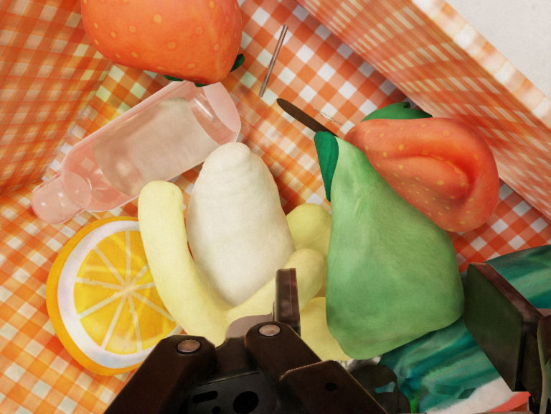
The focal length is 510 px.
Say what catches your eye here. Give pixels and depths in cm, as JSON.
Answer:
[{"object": "green toy", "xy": [399, 261], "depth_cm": 15.7}, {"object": "small pink bottle", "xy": [173, 136], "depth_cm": 18.1}, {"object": "red plush strawberry", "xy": [464, 177], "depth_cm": 14.5}]

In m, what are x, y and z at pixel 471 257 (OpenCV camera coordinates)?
(0.085, 0.022, 0.219)

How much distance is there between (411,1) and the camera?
0.093 meters

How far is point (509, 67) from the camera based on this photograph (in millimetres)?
96

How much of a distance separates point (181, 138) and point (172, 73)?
1.26 inches

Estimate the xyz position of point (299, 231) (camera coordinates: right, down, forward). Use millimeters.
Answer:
(9, 9, 198)

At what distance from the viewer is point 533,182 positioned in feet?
0.533

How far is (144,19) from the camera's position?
0.458 feet

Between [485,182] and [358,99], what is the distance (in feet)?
0.214

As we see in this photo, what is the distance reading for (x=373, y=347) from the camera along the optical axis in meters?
0.174

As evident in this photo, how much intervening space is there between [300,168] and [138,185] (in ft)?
0.218

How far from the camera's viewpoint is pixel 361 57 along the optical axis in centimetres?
18.7

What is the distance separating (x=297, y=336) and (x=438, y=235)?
0.077 meters

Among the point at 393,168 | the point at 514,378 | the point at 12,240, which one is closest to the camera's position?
the point at 514,378

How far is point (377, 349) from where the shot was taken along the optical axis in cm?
17.5

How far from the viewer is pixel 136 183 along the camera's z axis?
194mm

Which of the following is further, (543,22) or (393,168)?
(543,22)

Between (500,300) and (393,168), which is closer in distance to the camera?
(500,300)
